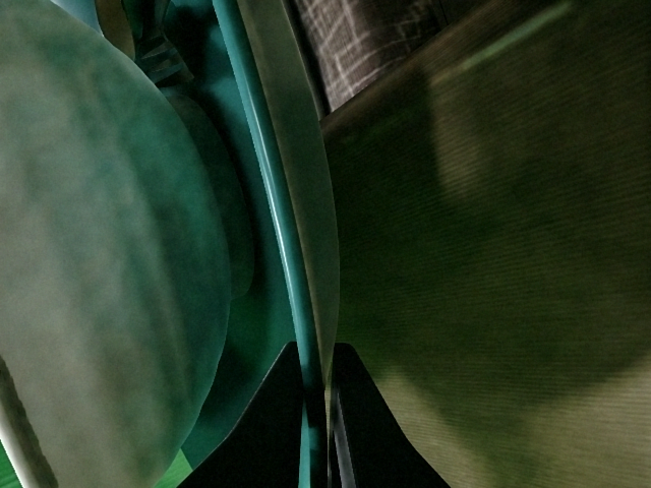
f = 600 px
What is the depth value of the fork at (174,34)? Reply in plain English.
Somewhere near 5.8 inches.
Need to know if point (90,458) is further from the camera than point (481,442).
Nope.
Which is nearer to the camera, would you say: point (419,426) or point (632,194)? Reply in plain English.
Point (632,194) is closer.
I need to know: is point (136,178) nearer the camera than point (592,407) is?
Yep.
